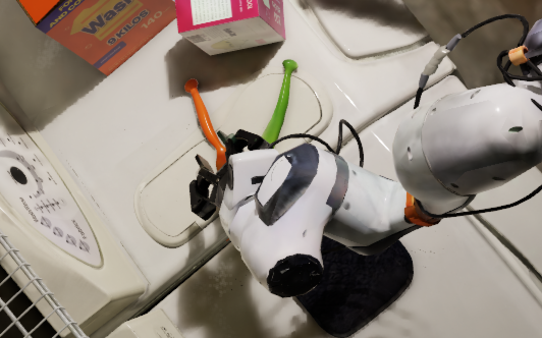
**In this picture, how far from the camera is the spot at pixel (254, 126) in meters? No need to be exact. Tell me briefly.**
Looks like 2.2m.

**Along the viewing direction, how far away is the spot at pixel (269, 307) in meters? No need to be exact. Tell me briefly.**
About 2.1m.

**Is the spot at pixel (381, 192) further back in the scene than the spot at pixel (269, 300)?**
no

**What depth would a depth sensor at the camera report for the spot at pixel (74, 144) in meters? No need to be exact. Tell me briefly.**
Approximately 2.2m.

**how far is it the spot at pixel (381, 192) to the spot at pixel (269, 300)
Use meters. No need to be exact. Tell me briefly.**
0.4m or so.

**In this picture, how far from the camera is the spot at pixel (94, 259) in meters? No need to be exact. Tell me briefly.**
Around 2.1m.

